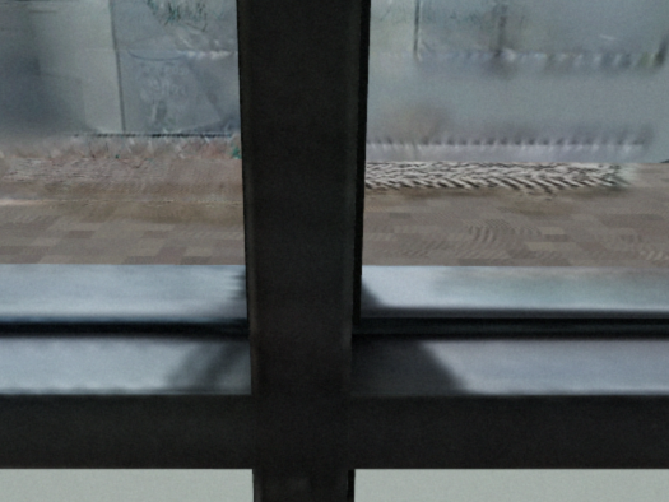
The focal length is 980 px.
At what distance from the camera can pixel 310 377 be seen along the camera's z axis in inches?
16.97

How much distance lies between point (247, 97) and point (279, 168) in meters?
0.032

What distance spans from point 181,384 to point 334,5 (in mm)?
189

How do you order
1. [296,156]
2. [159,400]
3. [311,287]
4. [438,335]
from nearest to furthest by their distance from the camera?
[296,156], [311,287], [159,400], [438,335]

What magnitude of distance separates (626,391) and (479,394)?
0.067 meters

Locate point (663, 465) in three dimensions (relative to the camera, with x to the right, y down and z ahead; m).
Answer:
(0.154, 0.101, 0.462)

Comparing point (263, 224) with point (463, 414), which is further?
point (463, 414)

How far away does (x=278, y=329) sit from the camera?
41.8 centimetres

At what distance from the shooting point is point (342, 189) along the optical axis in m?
0.384

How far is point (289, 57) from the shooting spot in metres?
0.356

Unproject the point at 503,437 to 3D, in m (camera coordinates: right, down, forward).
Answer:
(0.078, 0.086, 0.451)

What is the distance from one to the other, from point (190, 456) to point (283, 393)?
58mm

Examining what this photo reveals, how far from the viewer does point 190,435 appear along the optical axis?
44.7 centimetres

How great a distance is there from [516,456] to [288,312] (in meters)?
0.133

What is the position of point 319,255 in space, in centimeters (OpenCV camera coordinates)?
(-0.6, 0.2, 39.9)

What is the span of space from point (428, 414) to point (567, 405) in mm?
63

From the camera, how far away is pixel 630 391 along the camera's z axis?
443mm

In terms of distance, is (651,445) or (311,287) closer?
(311,287)

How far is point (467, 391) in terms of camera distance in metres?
0.441

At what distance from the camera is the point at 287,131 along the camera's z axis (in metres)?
0.371

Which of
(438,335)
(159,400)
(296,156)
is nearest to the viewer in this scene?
(296,156)

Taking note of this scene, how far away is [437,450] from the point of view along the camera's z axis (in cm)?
45.5

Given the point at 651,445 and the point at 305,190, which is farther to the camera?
the point at 651,445
